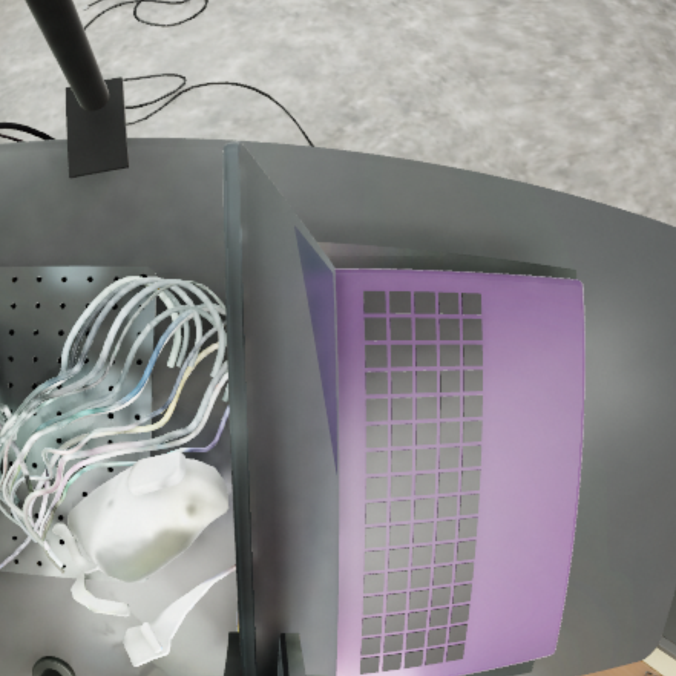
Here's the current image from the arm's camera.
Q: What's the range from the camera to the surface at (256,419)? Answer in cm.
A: About 14.4 cm.
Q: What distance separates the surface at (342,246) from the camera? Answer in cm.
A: About 41.9 cm.
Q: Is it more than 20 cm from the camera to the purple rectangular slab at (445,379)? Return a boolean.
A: True
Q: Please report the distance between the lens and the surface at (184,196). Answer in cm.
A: About 48.5 cm.
